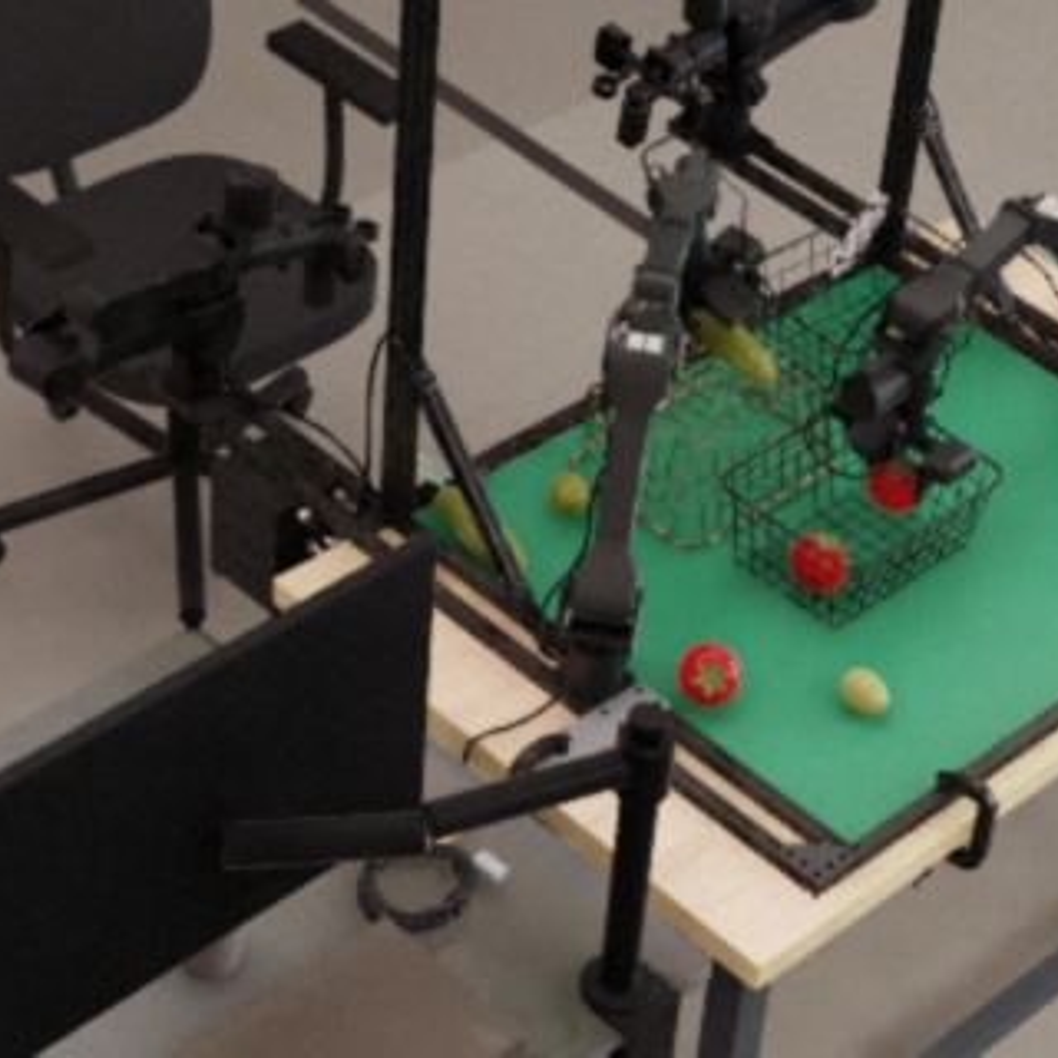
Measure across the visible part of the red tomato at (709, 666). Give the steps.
Real size: about 7.3 cm
Opposite edges: (709, 641), (709, 706)
Apparent size = 706 - 641 = 65 px
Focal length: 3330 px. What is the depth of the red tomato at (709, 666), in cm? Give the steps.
Distance from the camera = focal length * real size / apparent size = 3330 * 7.3 / 65 = 374.0 cm
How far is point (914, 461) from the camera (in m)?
3.952
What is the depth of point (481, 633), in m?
3.771
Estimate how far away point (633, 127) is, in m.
4.415
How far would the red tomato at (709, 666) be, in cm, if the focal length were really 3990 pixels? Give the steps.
Distance from the camera = focal length * real size / apparent size = 3990 * 7.3 / 65 = 448.1 cm
